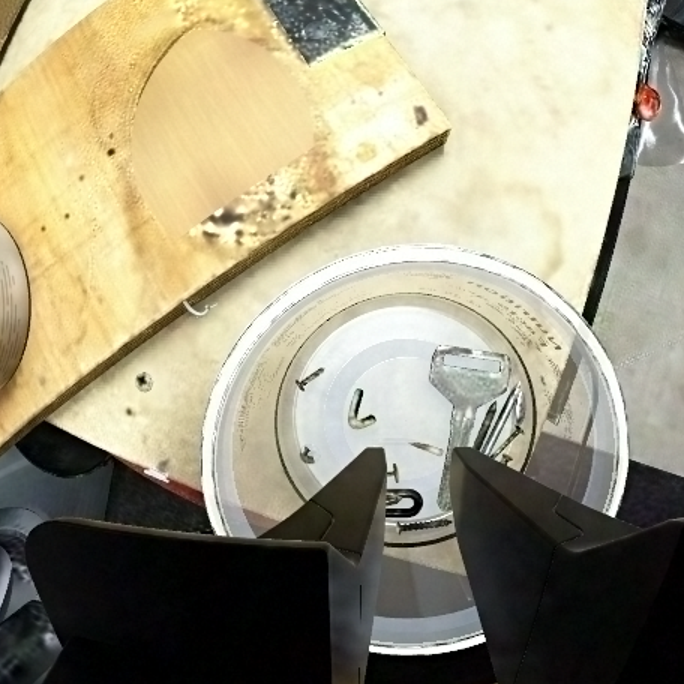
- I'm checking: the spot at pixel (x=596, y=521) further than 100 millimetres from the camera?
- No
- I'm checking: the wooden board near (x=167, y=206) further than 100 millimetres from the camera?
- Yes
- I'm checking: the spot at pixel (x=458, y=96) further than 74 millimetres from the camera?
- Yes
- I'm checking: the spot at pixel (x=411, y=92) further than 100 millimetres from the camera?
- Yes
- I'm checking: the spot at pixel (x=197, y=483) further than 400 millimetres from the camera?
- No
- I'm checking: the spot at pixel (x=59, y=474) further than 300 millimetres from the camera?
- Yes
